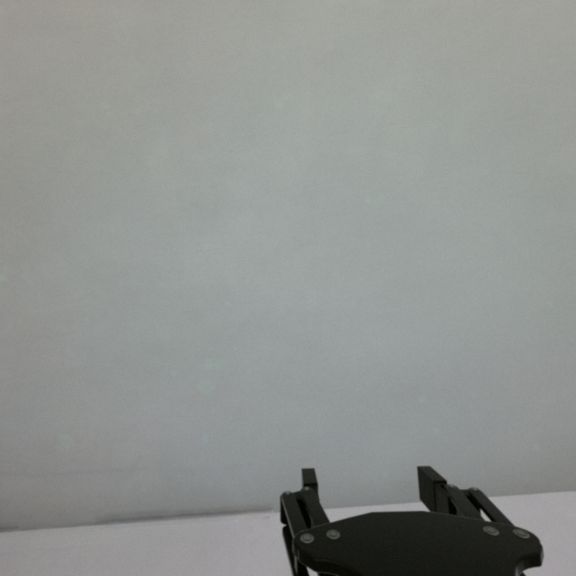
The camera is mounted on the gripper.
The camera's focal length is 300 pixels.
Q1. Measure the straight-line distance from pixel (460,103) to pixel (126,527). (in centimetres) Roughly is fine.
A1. Approx. 65 centimeters

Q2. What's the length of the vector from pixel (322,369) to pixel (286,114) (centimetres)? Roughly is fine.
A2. Approx. 32 centimeters

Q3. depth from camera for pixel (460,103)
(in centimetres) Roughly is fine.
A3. Approx. 39 centimeters

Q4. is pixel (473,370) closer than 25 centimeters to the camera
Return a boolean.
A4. False

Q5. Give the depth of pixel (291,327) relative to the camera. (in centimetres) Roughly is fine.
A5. Approx. 37 centimeters

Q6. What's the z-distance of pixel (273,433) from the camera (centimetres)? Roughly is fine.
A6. Approx. 36 centimeters

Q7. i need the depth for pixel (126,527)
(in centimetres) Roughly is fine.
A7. Approx. 33 centimeters

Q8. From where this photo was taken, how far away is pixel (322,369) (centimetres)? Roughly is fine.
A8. Approx. 37 centimeters

